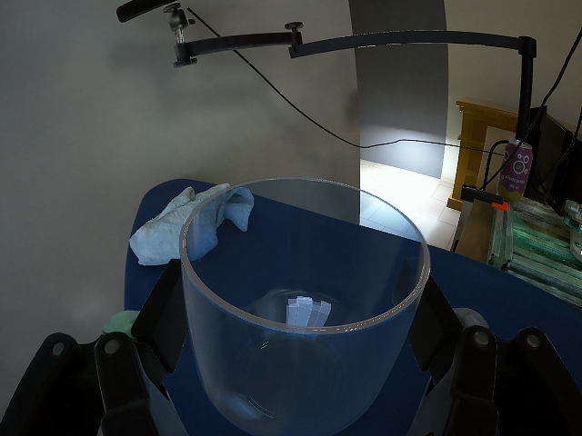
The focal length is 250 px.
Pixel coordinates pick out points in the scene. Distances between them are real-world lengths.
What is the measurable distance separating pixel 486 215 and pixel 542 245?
15.5cm

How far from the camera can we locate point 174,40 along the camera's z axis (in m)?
0.366

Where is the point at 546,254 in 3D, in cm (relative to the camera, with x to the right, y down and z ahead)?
(43.8, 6.3, 27.2)

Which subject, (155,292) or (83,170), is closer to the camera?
(155,292)

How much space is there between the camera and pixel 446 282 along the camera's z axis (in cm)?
19.4

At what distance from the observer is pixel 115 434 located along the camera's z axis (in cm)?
2.5

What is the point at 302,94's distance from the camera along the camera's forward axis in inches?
25.31

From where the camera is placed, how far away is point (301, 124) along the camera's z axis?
0.678 metres

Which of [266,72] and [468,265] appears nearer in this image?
[468,265]

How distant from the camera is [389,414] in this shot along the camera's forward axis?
11.1 centimetres

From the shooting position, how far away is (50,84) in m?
0.239

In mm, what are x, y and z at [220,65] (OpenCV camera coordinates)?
(-149, -322, 456)

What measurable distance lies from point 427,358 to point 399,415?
0.303 ft

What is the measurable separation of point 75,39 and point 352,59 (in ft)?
2.621

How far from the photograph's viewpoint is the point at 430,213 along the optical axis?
5.781ft

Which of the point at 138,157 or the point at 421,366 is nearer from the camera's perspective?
the point at 421,366

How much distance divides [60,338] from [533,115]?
2.312ft
